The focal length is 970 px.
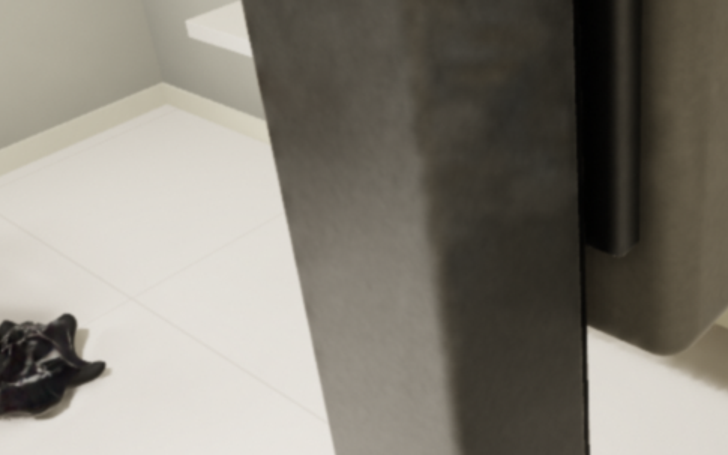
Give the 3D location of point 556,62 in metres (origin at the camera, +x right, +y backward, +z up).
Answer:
(0.081, -0.399, 0.070)

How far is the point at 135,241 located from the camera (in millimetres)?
2491

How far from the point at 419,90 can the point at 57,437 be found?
172.8 cm

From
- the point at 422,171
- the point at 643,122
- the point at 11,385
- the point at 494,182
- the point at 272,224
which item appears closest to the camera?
the point at 422,171

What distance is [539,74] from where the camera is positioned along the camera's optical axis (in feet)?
1.29

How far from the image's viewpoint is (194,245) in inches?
95.85

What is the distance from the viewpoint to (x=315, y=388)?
1918 millimetres

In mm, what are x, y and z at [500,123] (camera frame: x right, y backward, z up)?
(55, -385, 42)

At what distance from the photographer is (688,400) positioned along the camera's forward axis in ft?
5.68

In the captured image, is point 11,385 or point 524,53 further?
point 11,385

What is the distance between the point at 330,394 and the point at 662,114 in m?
0.22

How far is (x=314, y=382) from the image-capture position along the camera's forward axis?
1933mm

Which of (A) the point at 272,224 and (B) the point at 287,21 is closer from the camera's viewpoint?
(B) the point at 287,21

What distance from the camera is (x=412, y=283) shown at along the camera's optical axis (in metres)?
0.40

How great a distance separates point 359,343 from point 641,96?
0.577ft

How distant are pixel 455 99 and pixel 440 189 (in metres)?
0.04

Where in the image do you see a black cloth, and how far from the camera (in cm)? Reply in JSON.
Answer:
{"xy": [42, 355], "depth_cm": 202.1}

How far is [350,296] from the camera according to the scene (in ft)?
1.46
